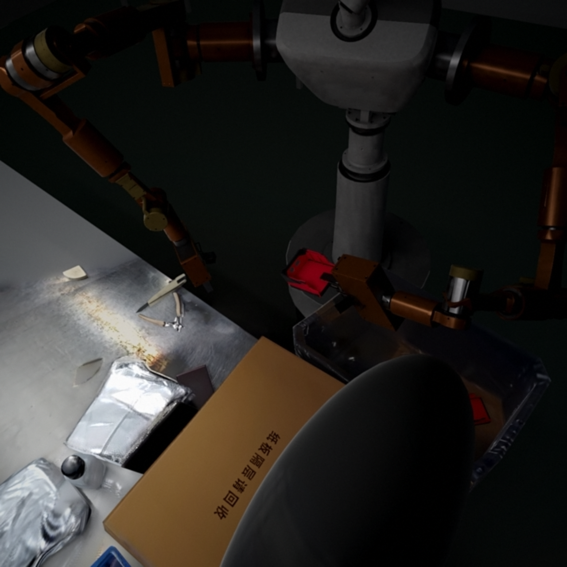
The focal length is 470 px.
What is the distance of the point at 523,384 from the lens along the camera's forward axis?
1.132m

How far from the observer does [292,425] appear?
96.5 cm

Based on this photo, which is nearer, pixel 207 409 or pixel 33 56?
pixel 33 56

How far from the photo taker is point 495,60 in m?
0.883

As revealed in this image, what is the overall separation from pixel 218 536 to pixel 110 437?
31.5 centimetres

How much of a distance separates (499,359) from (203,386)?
2.388 feet

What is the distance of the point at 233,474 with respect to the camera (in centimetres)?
91.3

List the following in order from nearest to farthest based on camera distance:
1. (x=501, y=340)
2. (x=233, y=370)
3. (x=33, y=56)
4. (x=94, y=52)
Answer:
(x=33, y=56) < (x=94, y=52) < (x=233, y=370) < (x=501, y=340)

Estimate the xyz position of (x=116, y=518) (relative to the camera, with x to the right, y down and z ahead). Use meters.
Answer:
(-0.311, 0.439, 0.873)

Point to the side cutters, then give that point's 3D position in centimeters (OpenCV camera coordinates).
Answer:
(180, 314), at (-26.7, 8.0, 121.7)

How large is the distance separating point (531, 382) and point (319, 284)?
1.885ft

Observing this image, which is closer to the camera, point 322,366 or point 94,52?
point 94,52

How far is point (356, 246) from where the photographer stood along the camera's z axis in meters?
1.594

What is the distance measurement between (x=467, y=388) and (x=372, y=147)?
0.737m

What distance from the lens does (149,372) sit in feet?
3.642

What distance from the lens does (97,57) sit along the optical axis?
84.6cm

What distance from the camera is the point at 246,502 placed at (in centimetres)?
88.1

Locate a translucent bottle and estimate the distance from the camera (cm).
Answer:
(94, 473), 92.7 cm

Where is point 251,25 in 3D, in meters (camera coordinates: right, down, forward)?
(-0.069, -0.554, 1.005)

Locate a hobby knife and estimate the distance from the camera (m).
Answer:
(179, 282), 1.284 m
